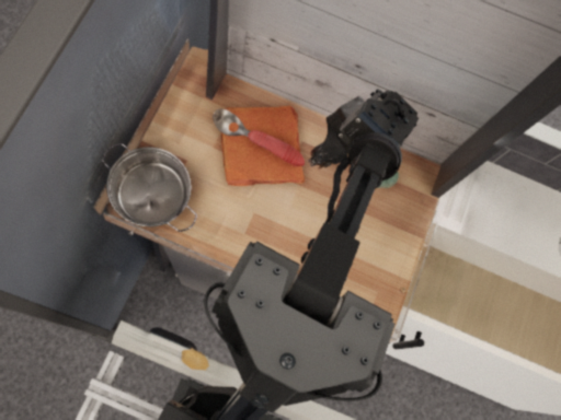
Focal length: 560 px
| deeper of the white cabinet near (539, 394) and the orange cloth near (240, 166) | the white cabinet |
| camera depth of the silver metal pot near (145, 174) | 72.0 cm |
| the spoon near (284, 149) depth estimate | 73.0 cm |
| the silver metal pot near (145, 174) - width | 10.2 cm |
